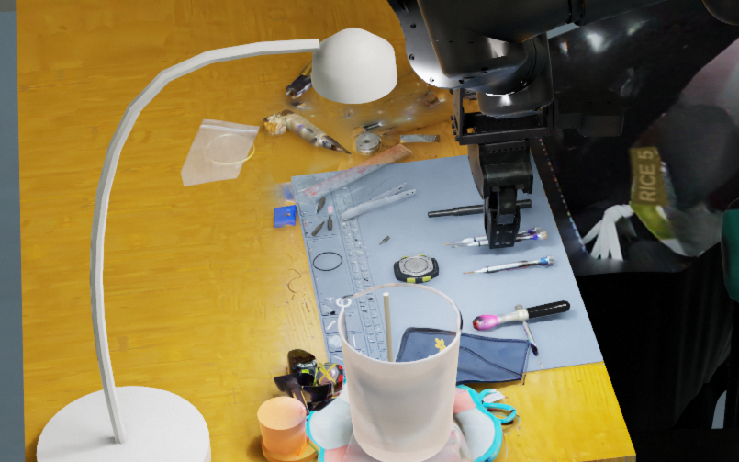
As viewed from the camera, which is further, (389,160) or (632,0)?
(389,160)

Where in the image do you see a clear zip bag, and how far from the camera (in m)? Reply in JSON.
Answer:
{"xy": [223, 156], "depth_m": 2.498}

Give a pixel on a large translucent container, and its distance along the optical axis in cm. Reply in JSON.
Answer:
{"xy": [415, 388], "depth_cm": 199.7}

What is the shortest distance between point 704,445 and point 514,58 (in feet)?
3.96

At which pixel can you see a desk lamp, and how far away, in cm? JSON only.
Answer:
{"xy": [160, 444], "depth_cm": 208.0}

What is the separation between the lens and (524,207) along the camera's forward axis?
240.0 cm

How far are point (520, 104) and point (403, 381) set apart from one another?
0.978ft

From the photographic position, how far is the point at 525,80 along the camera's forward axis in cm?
204.6

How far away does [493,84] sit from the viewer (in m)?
1.98

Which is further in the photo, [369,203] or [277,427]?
[369,203]

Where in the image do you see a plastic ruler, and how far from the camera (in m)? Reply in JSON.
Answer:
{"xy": [389, 153], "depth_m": 2.493}

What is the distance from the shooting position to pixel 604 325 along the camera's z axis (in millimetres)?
2911

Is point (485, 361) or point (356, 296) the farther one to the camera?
point (485, 361)

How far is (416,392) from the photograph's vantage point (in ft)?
6.57

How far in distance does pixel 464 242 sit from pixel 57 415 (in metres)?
0.51

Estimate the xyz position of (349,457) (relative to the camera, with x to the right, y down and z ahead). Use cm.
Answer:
(-2.0, 22.4, 208.2)

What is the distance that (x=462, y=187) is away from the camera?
2441 millimetres

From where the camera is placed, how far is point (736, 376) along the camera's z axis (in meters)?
3.11

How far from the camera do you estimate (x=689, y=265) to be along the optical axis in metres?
2.91

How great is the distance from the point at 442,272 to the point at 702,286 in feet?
2.49

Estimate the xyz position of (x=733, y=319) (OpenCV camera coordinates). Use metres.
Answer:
(0.544, 0.132, 3.151)
